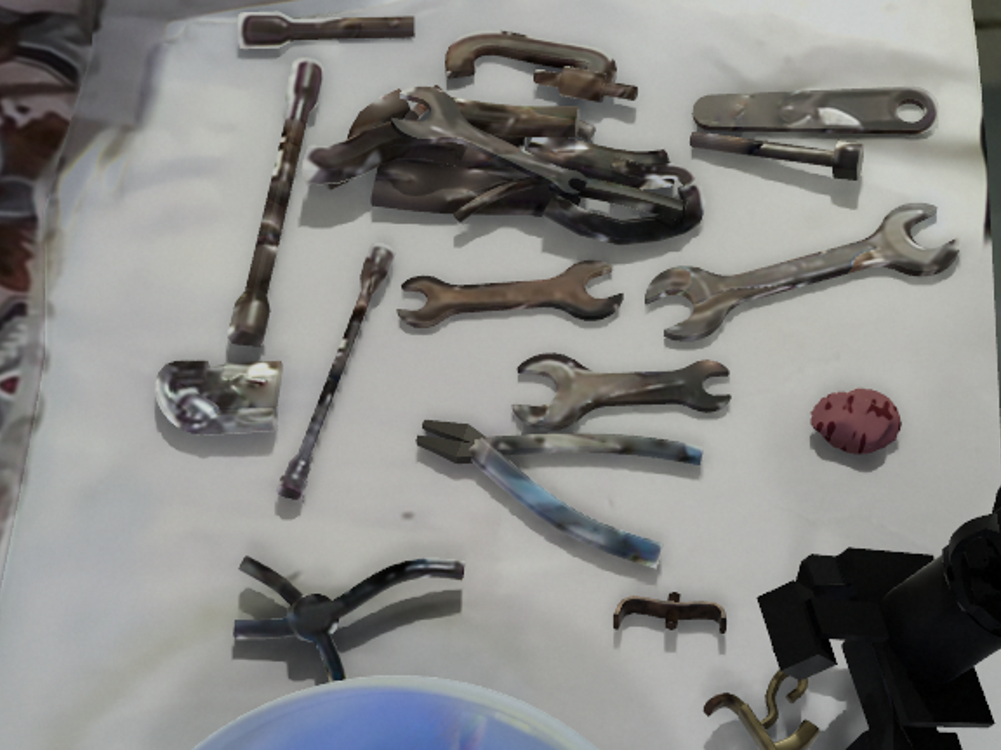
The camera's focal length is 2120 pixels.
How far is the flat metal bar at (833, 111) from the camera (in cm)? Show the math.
Real size ≈ 16.1 cm
Opposite edges: (693, 111), (938, 111)
Apparent size = 938 − 693 = 245 px
Distance = focal length × real size ÷ apparent size = 2120 × 16.1 ÷ 245 = 139.3 cm
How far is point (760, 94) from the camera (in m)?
1.419
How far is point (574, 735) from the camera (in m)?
1.131
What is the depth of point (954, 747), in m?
1.150
